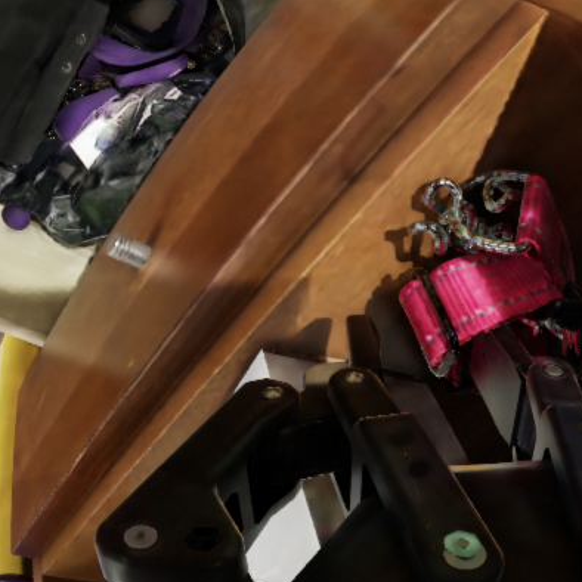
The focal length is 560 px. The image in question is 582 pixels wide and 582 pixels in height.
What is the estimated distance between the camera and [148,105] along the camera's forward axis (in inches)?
15.45

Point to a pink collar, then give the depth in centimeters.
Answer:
[471, 297], 15.2 centimeters

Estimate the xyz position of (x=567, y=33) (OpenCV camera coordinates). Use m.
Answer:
(0.078, -0.075, 0.134)

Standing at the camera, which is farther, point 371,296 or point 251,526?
point 371,296

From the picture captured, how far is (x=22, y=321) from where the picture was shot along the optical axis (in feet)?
1.140

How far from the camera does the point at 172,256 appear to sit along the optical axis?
0.692ft

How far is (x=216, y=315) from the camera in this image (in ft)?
0.617

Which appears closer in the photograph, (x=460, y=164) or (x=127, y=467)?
(x=460, y=164)

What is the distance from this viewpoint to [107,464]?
0.225 meters

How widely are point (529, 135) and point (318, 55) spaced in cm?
7.8

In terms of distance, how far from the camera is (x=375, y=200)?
0.159 metres

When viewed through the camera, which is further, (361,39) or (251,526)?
(361,39)

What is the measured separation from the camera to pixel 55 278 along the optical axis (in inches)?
15.86

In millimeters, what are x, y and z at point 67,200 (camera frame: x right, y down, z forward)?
(-171, -71, 399)

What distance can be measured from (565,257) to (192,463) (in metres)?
0.128

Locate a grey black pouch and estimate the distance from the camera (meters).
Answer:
(8, 3), 0.280 meters

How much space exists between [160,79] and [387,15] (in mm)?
278

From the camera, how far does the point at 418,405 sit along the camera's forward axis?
8.07 inches

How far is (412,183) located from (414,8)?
2.16 inches
